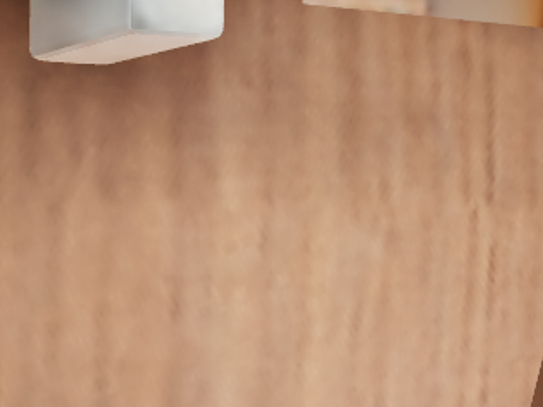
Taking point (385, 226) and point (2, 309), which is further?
point (385, 226)

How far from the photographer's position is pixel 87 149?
14.4 centimetres

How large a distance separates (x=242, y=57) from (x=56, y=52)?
3.4 centimetres

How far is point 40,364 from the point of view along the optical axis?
0.142m

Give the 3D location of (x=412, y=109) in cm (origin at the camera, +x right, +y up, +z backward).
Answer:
(1.8, 1.2, -16.4)

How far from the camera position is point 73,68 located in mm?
144

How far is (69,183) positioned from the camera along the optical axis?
143 millimetres

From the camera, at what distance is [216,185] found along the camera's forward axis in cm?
15.2

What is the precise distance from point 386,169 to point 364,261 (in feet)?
0.038

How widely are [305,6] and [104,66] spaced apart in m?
0.027

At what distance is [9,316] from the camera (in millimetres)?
140

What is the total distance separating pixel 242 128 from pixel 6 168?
0.029m

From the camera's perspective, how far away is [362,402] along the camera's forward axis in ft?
0.529

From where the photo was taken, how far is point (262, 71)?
15.5 centimetres

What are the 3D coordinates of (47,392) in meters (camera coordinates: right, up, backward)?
(-0.025, -0.021, -0.142)

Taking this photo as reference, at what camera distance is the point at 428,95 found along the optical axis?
16.5cm

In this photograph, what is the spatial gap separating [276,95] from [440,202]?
1.05 inches

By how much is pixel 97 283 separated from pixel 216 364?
0.69 inches

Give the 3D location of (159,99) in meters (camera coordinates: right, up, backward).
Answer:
(-0.013, 0.012, -0.148)
